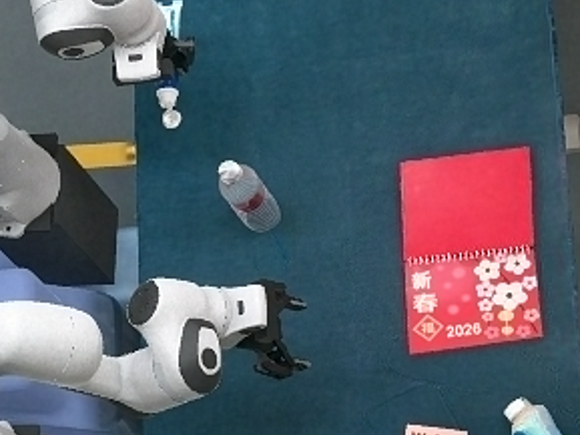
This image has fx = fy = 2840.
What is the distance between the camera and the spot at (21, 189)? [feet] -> Depth: 15.1 feet.
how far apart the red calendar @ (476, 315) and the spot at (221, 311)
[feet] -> The distance is about 1.6 feet.
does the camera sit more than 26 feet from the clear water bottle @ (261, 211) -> no
